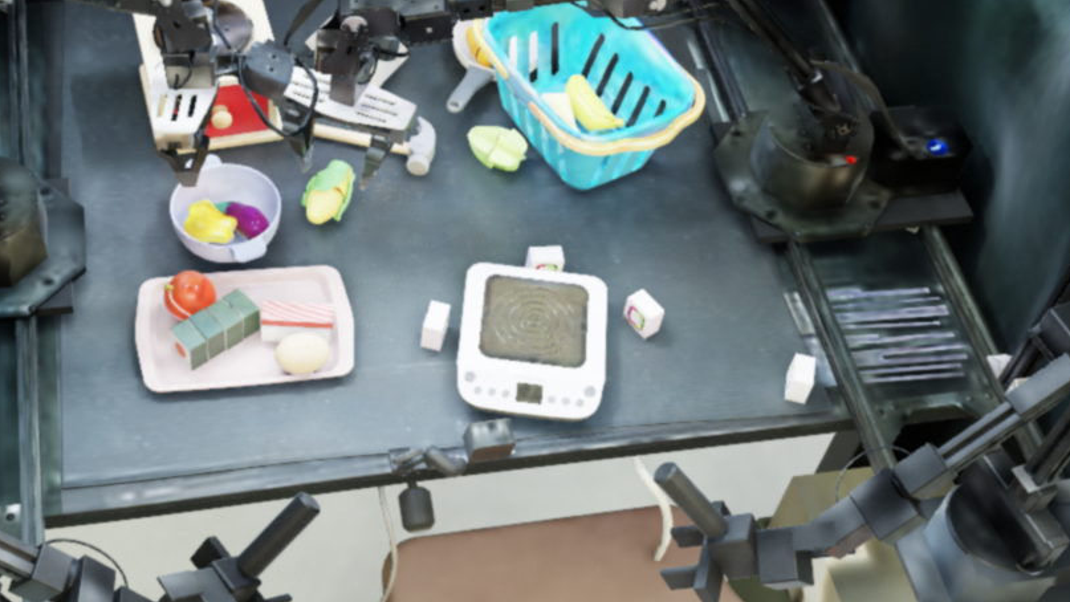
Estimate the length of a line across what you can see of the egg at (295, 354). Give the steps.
Real size ≈ 5.7 cm
Endpoints: (274, 354), (330, 354)
Apparent size = 330 − 274 = 56 px
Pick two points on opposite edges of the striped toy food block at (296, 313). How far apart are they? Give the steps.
Real size ≈ 7.6 cm
Endpoints: (261, 312), (333, 316)
Apparent size = √((333 − 261)² + (316 − 312)²) = 72 px
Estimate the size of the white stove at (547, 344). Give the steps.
Real size ≈ 15.5 cm
Endpoints: (460, 334), (605, 351)
Apparent size = √((605 − 460)² + (351 − 334)²) = 146 px
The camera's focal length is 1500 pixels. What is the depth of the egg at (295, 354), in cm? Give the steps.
Distance from the camera = focal length × real size / apparent size = 1500 × 5.7 / 56 = 152.7 cm
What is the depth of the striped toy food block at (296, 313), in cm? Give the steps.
Distance from the camera = focal length × real size / apparent size = 1500 × 7.6 / 72 = 158.3 cm
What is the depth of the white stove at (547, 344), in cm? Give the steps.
Distance from the camera = focal length × real size / apparent size = 1500 × 15.5 / 146 = 159.2 cm
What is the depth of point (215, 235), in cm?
162.3
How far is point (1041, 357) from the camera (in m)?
1.57
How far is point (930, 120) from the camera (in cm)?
178.2
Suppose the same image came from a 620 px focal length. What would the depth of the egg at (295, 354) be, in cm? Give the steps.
Distance from the camera = focal length × real size / apparent size = 620 × 5.7 / 56 = 63.1 cm
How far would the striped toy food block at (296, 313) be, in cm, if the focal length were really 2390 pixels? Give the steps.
Distance from the camera = focal length × real size / apparent size = 2390 × 7.6 / 72 = 252.3 cm
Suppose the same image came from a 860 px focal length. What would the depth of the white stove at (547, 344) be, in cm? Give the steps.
Distance from the camera = focal length × real size / apparent size = 860 × 15.5 / 146 = 91.3 cm
